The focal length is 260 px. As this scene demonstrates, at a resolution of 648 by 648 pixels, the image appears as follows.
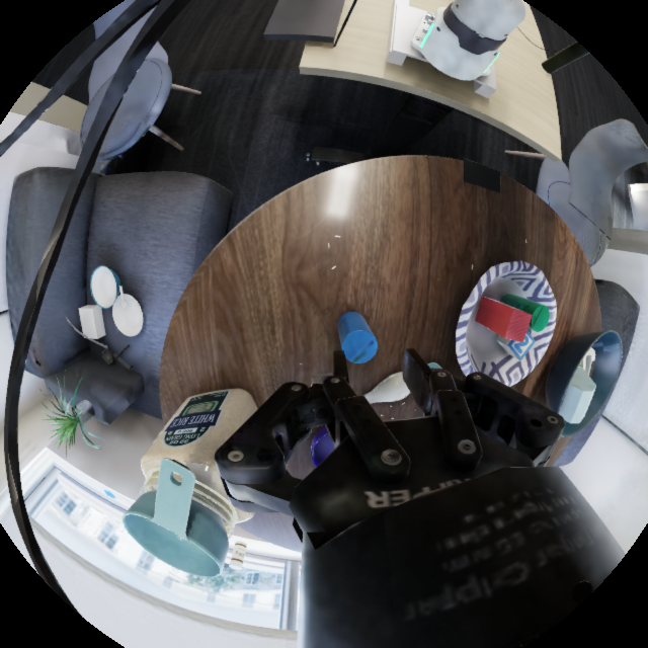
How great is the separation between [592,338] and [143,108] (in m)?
1.439

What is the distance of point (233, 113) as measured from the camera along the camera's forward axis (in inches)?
41.08

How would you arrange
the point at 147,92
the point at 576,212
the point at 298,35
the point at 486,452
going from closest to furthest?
1. the point at 486,452
2. the point at 298,35
3. the point at 147,92
4. the point at 576,212

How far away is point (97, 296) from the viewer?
0.830m

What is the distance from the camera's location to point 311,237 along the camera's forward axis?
0.242 meters

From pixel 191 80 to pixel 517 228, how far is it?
1.845 meters

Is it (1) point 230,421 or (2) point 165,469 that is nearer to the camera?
(2) point 165,469

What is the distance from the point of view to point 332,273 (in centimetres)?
25.3

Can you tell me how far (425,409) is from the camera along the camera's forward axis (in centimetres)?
12.5

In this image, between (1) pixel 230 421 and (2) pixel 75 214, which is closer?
(1) pixel 230 421

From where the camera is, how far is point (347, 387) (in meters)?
0.115

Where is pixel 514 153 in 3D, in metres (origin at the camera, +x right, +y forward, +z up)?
(1.123, 1.016, 1.004)

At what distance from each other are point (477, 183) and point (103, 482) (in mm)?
1423

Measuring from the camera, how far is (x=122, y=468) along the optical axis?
78.2 centimetres

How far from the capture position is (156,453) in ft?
0.597

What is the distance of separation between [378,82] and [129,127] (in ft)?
3.167

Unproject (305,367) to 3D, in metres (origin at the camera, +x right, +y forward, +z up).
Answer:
(-0.020, 0.281, -0.047)
